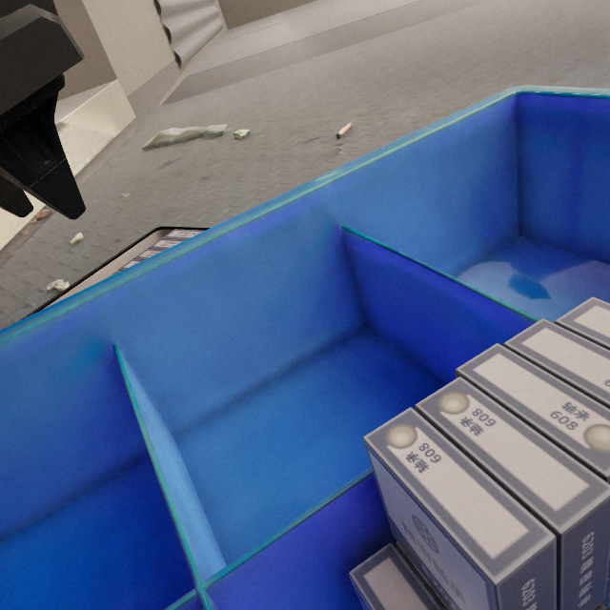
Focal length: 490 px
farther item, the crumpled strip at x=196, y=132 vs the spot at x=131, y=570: the crumpled strip at x=196, y=132
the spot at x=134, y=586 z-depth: 21.2 cm
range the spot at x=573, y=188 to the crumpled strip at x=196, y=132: 78.6 cm
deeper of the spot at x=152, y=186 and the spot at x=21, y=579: the spot at x=152, y=186
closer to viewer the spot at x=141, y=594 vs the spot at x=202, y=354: the spot at x=141, y=594
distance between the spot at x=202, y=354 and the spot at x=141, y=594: 11.3 cm
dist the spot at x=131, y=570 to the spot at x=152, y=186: 62.9 cm
